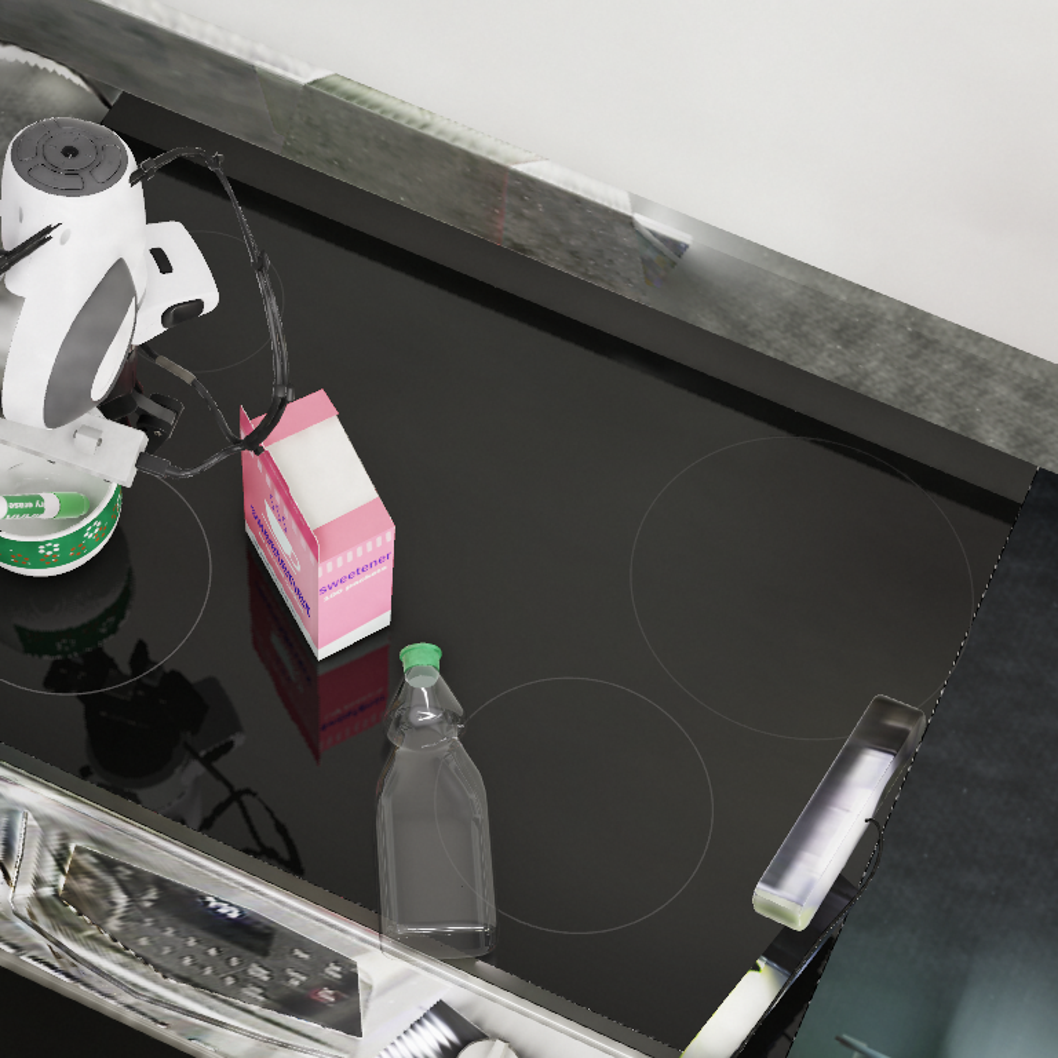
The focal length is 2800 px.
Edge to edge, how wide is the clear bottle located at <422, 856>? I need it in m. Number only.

0.08

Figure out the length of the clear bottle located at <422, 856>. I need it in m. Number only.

0.21

